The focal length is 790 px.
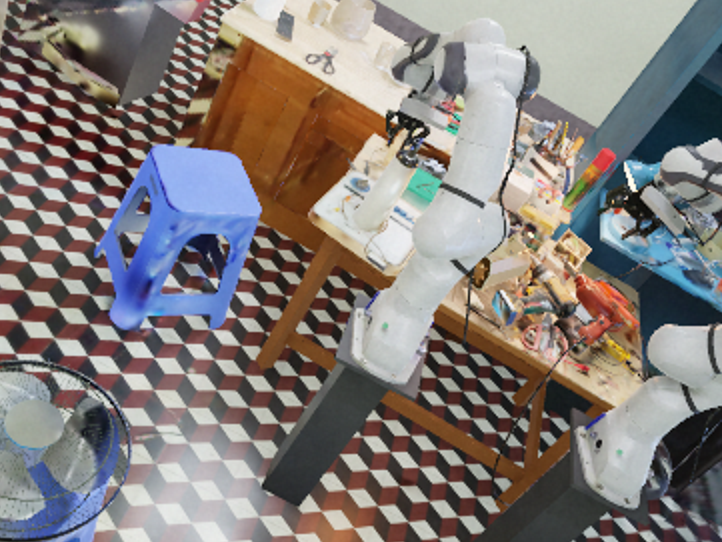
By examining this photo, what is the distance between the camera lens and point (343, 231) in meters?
1.985

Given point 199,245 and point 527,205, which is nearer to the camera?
point 527,205

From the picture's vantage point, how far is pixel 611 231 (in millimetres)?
2288

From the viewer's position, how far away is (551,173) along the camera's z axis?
8.183 ft

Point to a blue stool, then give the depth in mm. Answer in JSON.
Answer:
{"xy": [213, 187], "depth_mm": 2181}

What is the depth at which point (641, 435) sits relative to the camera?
5.828ft

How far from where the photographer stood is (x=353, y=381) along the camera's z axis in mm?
1816

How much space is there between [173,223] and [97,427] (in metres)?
0.780

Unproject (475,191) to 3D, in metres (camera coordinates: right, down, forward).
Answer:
(0.225, -0.158, 1.545)

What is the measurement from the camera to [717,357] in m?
1.587

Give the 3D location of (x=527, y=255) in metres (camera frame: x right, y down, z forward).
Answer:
(0.449, -0.044, 2.127)

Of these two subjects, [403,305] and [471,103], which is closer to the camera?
[471,103]

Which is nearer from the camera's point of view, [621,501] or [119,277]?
[621,501]

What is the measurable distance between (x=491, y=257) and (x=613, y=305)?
38.8cm

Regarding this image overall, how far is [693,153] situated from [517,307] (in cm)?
58.0

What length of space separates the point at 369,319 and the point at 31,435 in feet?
2.482

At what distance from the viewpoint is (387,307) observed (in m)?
1.736

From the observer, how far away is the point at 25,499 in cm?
125.9
